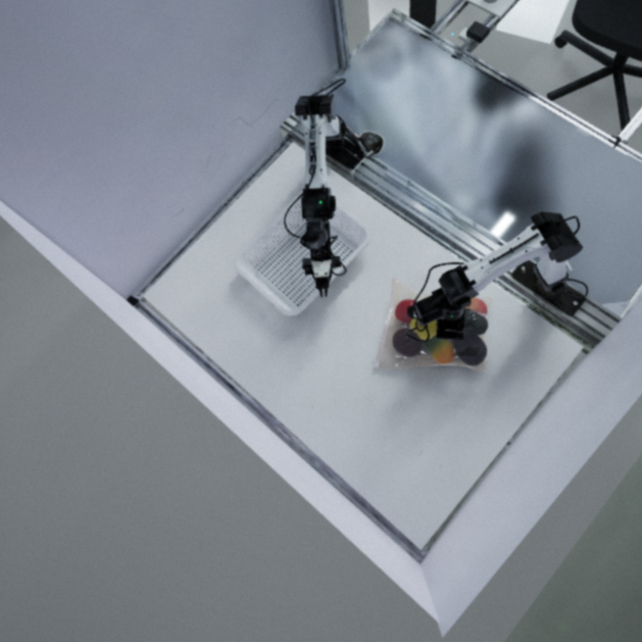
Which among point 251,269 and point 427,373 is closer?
point 427,373

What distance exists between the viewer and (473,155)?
1868 mm

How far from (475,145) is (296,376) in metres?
0.918

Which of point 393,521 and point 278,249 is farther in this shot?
point 278,249

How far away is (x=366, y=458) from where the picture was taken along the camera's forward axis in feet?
5.304

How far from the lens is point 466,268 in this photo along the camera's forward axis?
1.330 metres

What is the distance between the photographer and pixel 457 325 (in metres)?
1.491

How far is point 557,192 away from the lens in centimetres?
179.1

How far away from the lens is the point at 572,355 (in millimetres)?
1632

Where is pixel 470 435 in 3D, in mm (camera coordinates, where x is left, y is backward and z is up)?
(-400, -1601, -307)

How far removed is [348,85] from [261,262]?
703 millimetres

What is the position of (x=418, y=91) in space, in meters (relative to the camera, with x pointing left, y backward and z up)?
(-0.324, -1.970, 0.759)

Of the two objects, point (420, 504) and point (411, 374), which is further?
point (411, 374)

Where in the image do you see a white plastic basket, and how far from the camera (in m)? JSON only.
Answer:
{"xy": [267, 285], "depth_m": 1.805}

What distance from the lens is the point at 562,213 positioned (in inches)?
69.58

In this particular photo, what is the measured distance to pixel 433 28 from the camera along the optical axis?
6.652 ft

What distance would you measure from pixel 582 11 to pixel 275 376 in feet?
6.166

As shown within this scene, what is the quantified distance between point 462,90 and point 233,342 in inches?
43.57
